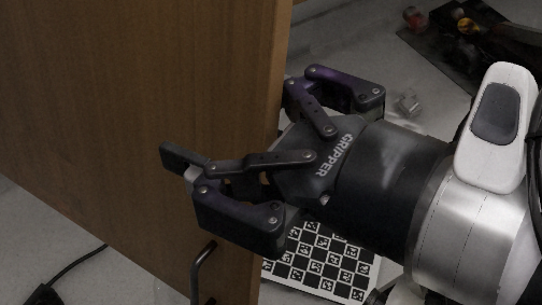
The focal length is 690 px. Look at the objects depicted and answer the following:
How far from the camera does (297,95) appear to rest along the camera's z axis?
0.450 metres

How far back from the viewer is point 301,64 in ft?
5.654

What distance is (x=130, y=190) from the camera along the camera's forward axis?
639mm

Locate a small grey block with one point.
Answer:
[411,112]

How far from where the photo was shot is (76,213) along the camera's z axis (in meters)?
0.751

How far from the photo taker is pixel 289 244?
1.345 m

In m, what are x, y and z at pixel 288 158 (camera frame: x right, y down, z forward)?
(0.010, 0.004, 0.403)

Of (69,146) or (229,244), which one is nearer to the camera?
(229,244)

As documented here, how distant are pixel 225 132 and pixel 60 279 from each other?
90.0 centimetres

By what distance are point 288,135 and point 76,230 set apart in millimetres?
1019

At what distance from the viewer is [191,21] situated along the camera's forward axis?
0.438 meters

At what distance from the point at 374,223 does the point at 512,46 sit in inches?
54.35

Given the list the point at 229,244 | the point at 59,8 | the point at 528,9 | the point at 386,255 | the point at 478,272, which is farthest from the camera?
the point at 528,9

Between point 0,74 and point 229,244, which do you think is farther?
point 0,74

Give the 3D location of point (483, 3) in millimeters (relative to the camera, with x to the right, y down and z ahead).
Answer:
(601, -420, 1942)

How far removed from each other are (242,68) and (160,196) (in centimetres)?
21.3

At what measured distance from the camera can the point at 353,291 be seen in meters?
1.296

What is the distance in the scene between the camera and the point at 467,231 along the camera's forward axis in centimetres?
34.0
